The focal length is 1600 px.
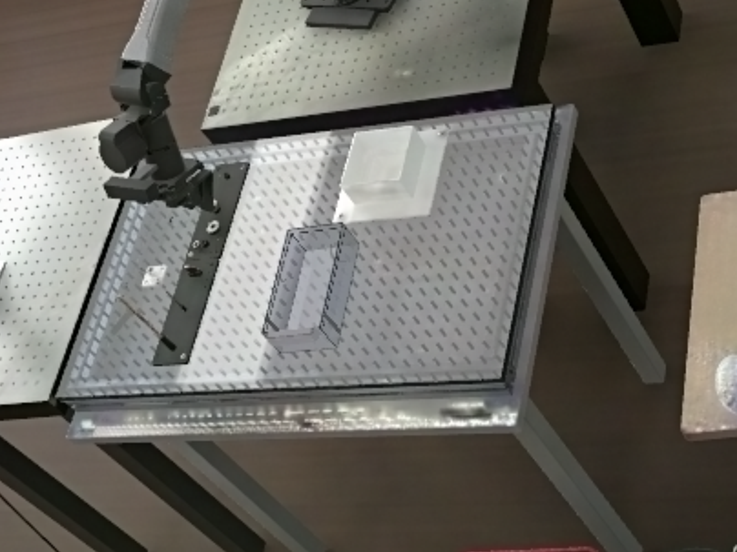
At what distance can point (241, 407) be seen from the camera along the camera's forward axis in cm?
253.2

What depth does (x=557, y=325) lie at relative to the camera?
10.636ft

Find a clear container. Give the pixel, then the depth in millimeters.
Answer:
[316, 277], 2532 millimeters

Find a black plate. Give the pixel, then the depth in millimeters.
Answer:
[227,179], 2750 millimeters

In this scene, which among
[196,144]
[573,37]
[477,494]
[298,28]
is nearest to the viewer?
[298,28]

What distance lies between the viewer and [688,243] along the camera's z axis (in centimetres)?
320.7

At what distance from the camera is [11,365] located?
274.3cm

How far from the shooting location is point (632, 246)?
3124mm

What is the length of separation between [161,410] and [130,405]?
5.5cm

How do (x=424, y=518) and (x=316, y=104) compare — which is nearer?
(x=316, y=104)

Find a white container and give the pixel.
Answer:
(411, 159)

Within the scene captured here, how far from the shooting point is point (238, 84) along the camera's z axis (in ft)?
9.425

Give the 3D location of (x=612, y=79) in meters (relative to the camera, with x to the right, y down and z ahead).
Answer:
(0.546, -0.441, 3.548)

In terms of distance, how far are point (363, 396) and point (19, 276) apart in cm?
78.3

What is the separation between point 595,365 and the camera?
3146mm

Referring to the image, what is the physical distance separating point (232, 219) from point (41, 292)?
383mm

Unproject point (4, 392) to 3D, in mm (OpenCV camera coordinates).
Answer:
(-609, 195, 2713)

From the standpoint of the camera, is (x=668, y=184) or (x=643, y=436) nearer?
(x=643, y=436)

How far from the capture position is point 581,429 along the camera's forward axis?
3080 millimetres

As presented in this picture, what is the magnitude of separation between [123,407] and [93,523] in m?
0.695
